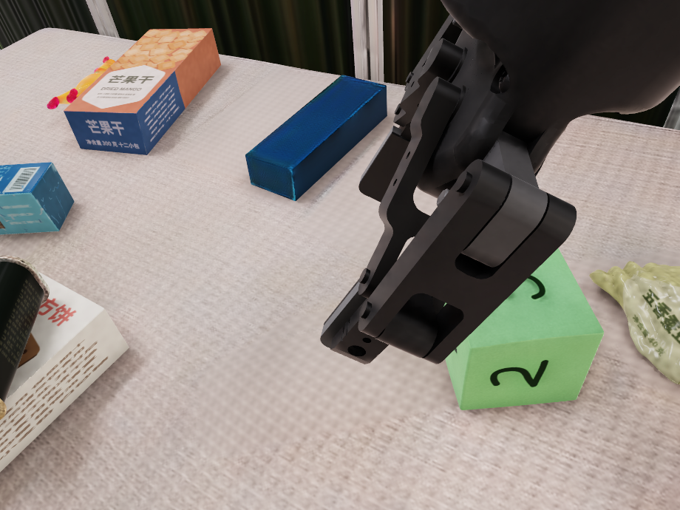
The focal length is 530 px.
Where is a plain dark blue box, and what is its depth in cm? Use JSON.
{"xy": [342, 118], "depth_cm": 50.5}
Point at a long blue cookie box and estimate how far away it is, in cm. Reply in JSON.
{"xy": [10, 199], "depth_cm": 47.1}
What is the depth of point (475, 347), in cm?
27.5
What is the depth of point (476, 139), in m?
0.14
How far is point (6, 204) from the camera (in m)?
0.48
